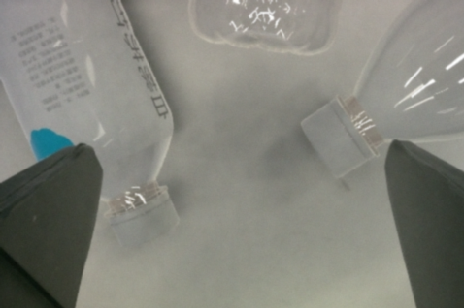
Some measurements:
For the surface at x=363, y=24, what's the left/right correction for the gripper? I need it in centimetres.
right: 6.0 centimeters
For the surface at x=462, y=169, what's the left/right correction for the gripper? I need it in centimetres.
right: 10.9 centimeters
For the surface at x=330, y=144, what's the left/right correction for the gripper? I need it in centimetres.
right: 3.7 centimeters
In the approach direction, what's the distance between the fingertips and the surface at x=363, y=24? I need it in centimetres.
about 10.3 centimeters
